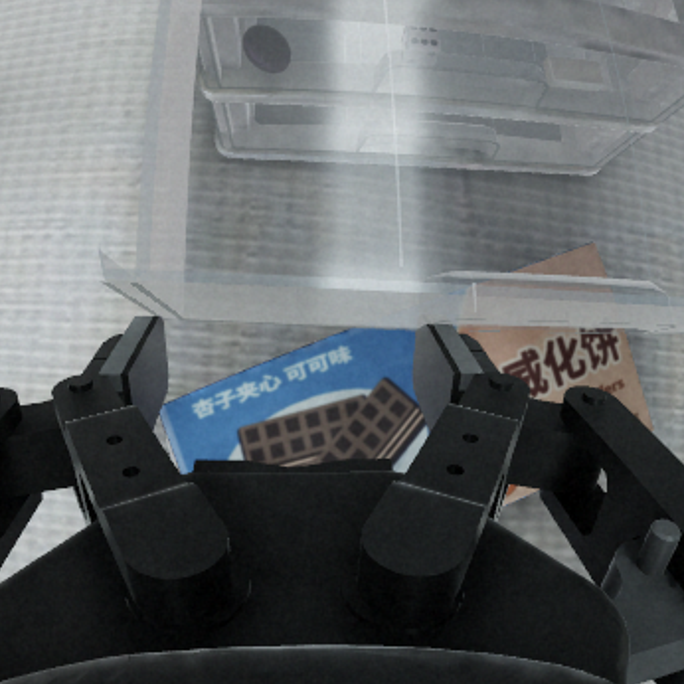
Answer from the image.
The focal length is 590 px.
Input: Guess how far the spot at pixel <153, 643> is from the lens.
Output: about 5.5 centimeters
Input: Guess how far the spot at pixel <66, 267> is from the lens.
Output: about 27.8 centimeters
Input: Guess how far the spot at pixel <20, 560> is from the lens.
Output: about 26.0 centimeters
Input: Guess how far the spot at pixel <147, 459> is from the lens.
Output: about 7.7 centimeters
